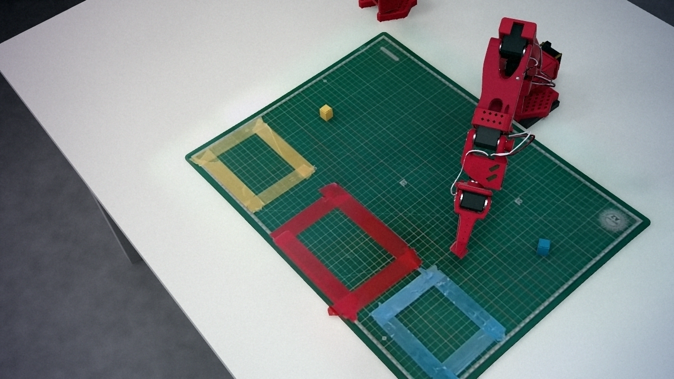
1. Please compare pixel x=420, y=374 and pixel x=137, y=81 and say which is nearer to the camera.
pixel x=420, y=374
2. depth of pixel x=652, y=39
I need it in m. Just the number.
1.38
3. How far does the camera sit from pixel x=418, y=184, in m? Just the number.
1.22
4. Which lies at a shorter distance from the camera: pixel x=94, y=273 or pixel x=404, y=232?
pixel x=404, y=232
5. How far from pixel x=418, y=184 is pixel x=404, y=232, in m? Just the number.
0.10
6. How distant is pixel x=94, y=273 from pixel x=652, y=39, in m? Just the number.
1.49
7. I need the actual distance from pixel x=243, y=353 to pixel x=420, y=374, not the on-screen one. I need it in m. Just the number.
0.25
